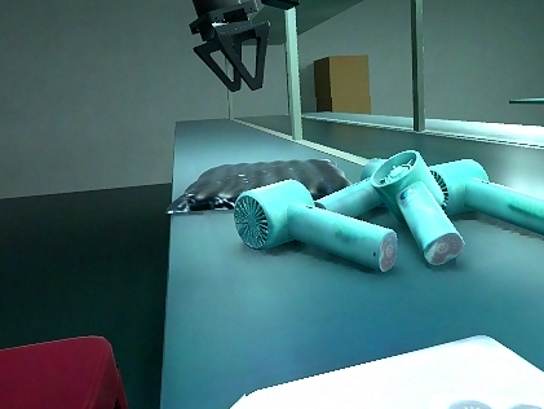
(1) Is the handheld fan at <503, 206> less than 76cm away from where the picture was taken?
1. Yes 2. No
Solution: 1. Yes
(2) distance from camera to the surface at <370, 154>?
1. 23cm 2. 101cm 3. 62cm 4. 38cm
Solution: 2. 101cm
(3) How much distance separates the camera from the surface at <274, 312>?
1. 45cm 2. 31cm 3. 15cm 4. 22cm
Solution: 2. 31cm
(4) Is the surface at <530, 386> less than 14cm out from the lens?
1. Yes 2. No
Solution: 2. No
